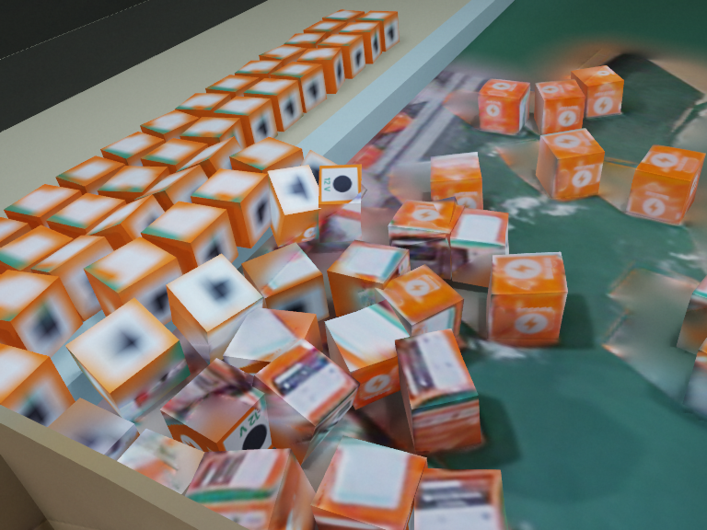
Q1. Does the gap between the lens and the surface at (463, 383) exceed 20 inches?
A1. no

Q2. Determine whether the scattered orange product boxes at (270, 328) is positioned farther from the camera than the surface at (63, 186).
A2. no

Q3. i need the depth for the orange box at (427, 375)
No need to be exact.
A3. 13 inches

Q4. Is the surface at (288, 524) at less than 20 inches from the camera?
A4. yes

Q5. How far into the scene is the surface at (381, 462), counting from the camera? No need to be exact.
A5. 12 inches

Q6. Of the surface at (596, 259) and the surface at (494, 425), which lies nearer to the camera?
A6. the surface at (494, 425)

Q7. what is distance of the surface at (498, 360) to the camera
No need to be exact.
A7. 16 inches

